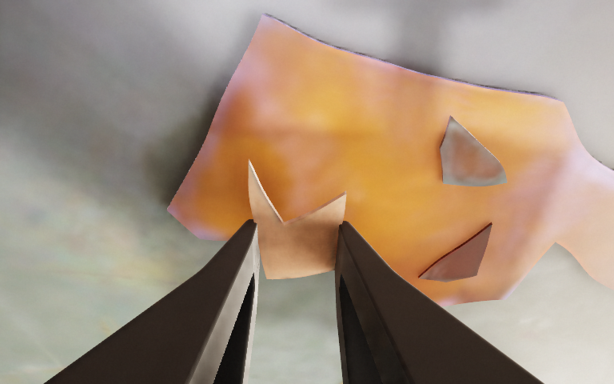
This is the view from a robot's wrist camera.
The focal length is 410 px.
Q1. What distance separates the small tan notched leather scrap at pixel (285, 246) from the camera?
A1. 11.3 centimetres.

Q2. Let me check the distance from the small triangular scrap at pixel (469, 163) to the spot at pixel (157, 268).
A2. 11.1 centimetres.

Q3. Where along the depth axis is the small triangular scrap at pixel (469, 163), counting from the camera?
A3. 12.0 centimetres.

